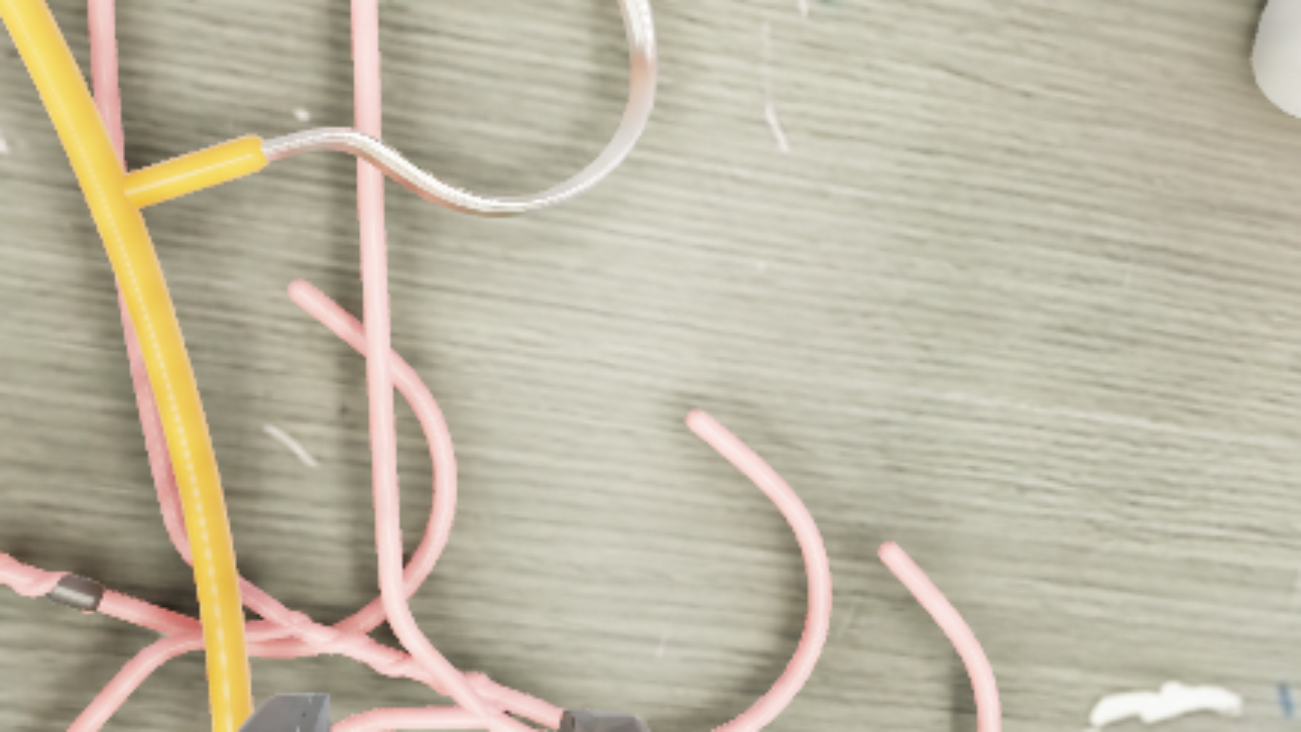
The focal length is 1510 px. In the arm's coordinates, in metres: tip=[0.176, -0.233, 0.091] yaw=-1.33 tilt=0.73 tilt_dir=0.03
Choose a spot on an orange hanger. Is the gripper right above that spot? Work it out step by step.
Orange hanger: at (198, 455)
Spot straight below the gripper: (339, 514)
Gap right in the picture ~ -0.023 m
Gap up in the picture ~ 0.013 m
Picture right, in the arm's axes = (cos(yaw), sin(yaw)) = (cos(-1.33), sin(-1.33)) = (0.238, -0.971)
Picture up, in the arm's axes = (-sin(yaw), cos(yaw)) = (0.971, 0.238)
Move = gap right * picture right + gap up * picture up = -0.023 * (0.238, -0.971) + 0.013 * (0.971, 0.238) = (0.007, 0.025) m
New position = tip + move = (0.176, -0.233) + (0.007, 0.025) = (0.183, -0.208) m
Distance to move = sqrt(0.007**2 + 0.025**2) = 0.026 m
Lined up (within 0.02 m)? 0.026 >= 0.02, so no
